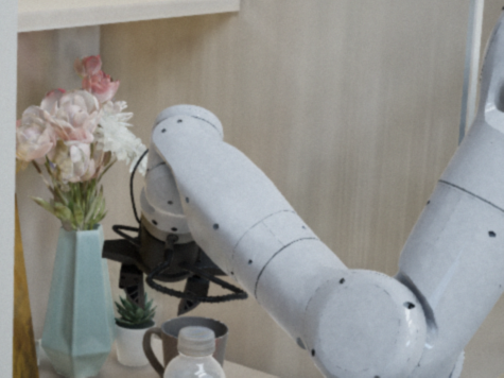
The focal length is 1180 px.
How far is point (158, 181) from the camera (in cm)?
117.8
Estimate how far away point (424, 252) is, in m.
0.97
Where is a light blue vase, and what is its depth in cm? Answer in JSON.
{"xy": [87, 349], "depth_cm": 157.8}
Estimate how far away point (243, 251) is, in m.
1.08
